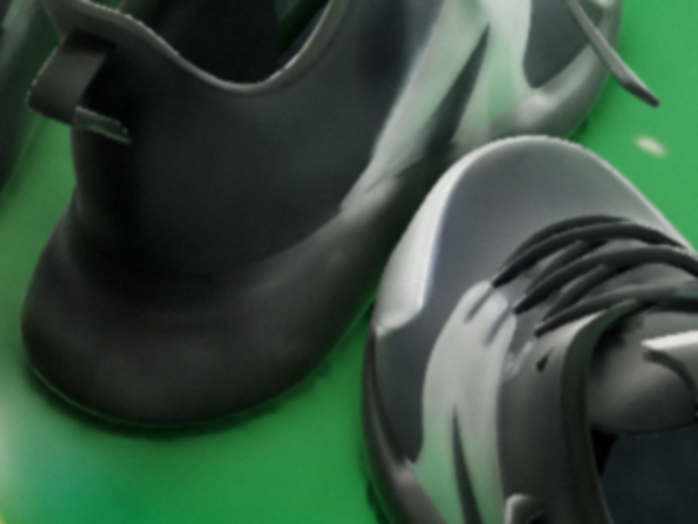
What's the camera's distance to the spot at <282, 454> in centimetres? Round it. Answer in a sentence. Along the camera's viewing axis, the spot at <282, 454> is 64 cm out.
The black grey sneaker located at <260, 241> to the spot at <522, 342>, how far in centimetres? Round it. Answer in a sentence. Measured in 3D, the distance from the black grey sneaker located at <260, 241> to the spot at <522, 342> is 10 cm.
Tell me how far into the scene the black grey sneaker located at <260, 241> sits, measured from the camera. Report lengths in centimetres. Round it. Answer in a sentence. The camera's distance to the black grey sneaker located at <260, 241> comes out to 63 cm.
